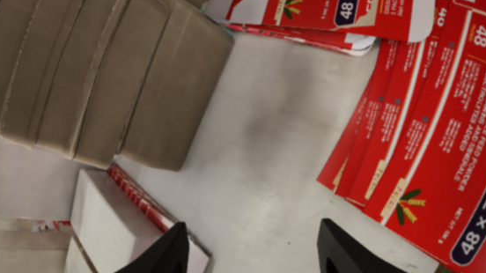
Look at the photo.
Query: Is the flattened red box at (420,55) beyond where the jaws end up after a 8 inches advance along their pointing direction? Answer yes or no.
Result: no
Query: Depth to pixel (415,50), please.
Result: 9.5 inches
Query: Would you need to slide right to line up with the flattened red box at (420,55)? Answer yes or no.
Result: yes
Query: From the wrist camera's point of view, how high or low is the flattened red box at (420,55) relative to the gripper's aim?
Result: 1.6 inches up
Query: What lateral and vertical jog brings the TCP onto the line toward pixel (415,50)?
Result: 6.4 inches right, 1.7 inches up
